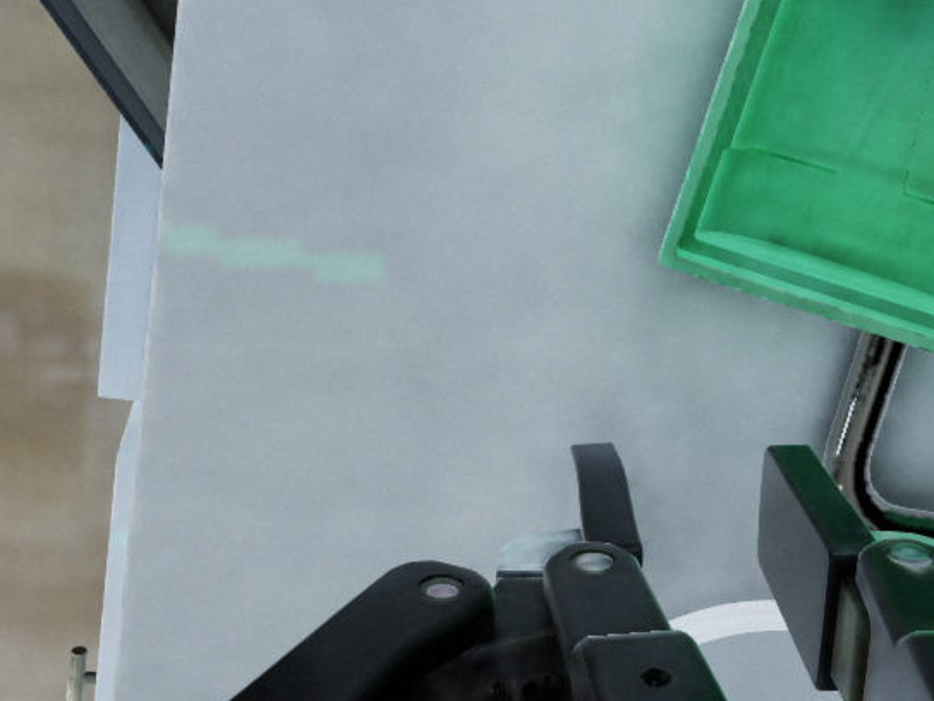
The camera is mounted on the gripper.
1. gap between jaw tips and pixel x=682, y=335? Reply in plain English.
Measured from the fingertips, pixel x=682, y=335 is 7.1 centimeters away.
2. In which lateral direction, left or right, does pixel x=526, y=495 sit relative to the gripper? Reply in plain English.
From the hand's current position, pixel x=526, y=495 is to the left.
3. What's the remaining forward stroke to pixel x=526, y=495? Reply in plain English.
To be level with pixel x=526, y=495, the gripper must still advance 6.3 centimeters.
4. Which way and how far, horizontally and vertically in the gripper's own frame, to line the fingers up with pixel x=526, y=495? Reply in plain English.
The alignment correction needed for pixel x=526, y=495 in the end effector's frame is 2.6 centimeters left and 3.0 centimeters down.
